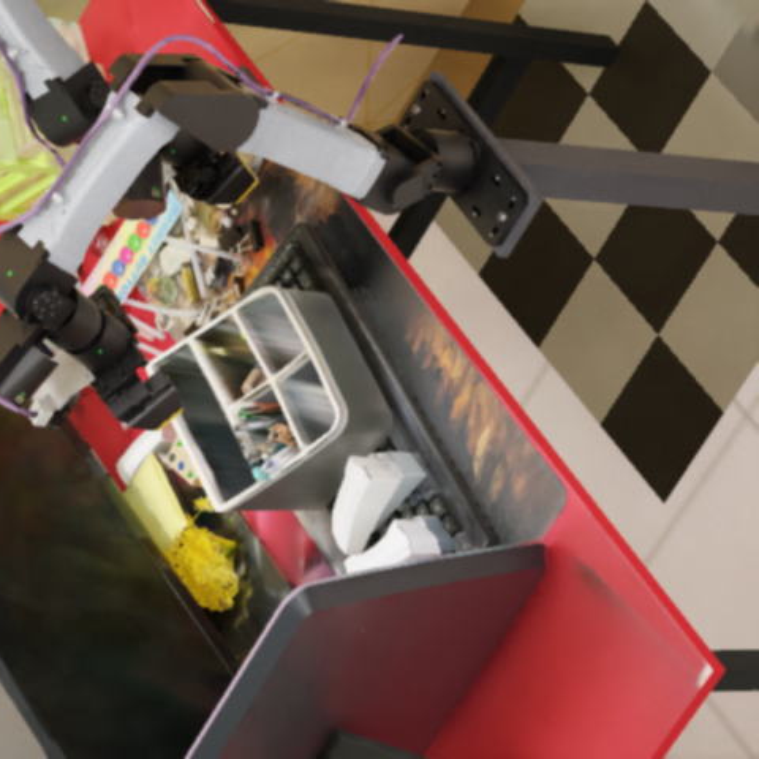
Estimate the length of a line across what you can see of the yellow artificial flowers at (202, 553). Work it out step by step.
True size: about 9.3 cm
Edges: (185, 528), (233, 597)
Size in pixels = sqrt((233 - 185)^2 + (597 - 528)^2) = 84 px
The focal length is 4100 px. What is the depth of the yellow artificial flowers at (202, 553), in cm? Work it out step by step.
Distance = focal length * true size / size in pixels = 4100 * 9.3 / 84 = 453.9 cm
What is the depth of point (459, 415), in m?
4.262
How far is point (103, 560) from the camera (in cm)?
442.0
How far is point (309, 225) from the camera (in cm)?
443.5
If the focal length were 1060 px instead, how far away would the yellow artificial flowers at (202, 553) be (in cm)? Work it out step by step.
Distance = focal length * true size / size in pixels = 1060 * 9.3 / 84 = 117.4 cm
